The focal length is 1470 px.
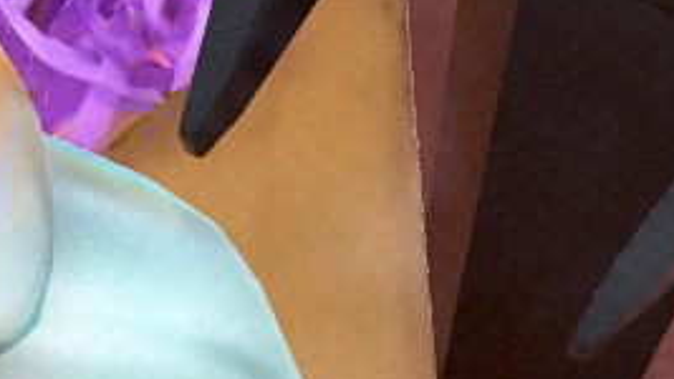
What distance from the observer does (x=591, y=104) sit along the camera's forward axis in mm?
694

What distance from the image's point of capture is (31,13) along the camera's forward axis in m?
0.437

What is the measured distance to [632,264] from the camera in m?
0.275

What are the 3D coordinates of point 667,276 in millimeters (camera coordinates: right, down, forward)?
(63, 17, 279)

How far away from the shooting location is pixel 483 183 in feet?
2.481

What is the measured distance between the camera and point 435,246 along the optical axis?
101.8 centimetres

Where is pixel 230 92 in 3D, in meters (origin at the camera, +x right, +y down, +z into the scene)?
(-0.021, -0.019, 0.301)

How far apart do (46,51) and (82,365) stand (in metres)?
0.280

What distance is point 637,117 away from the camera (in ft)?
2.312

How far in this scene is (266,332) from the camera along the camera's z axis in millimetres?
162

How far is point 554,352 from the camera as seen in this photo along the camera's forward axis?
3.137 ft

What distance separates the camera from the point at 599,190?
76.7 centimetres

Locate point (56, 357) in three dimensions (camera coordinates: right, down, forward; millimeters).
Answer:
(-30, 18, 159)

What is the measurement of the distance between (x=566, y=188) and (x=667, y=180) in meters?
0.053
